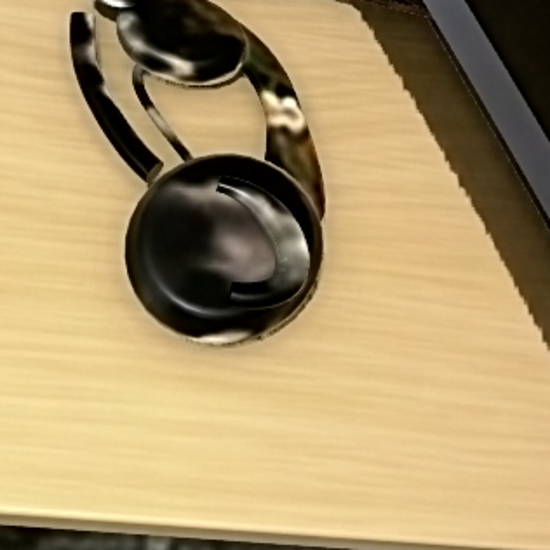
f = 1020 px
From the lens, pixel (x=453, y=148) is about 0.533m away.
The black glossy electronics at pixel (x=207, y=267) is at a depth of 0.446m.
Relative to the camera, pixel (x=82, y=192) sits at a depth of 0.483m.
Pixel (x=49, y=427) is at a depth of 0.431m.
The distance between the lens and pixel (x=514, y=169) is 0.534m.
